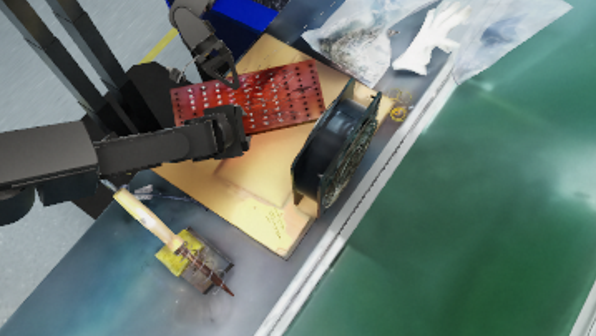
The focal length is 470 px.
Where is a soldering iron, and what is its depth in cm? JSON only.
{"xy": [123, 193], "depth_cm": 80.6}
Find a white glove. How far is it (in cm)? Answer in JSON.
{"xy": [444, 27], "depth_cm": 102.9}
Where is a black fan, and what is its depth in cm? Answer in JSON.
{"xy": [349, 135], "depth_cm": 79.1}
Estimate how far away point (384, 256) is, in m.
0.920
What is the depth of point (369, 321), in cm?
87.3
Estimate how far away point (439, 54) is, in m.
1.099
